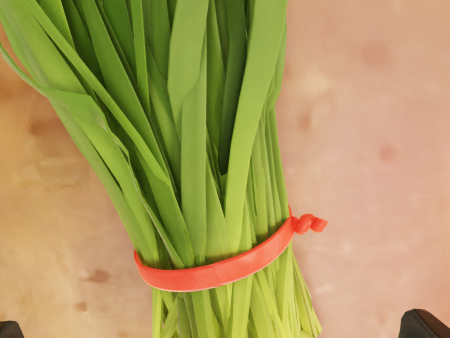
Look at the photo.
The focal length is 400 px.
* **pixel 14,253 L-R distance from jaws (centimetres):** left: 11.5
* **pixel 419,199 offset left or right of the gripper (centimetres):** right: 11.2
* **pixel 318,251 forward offset from the fingertips along the approach axis (centimetres):** 10.8
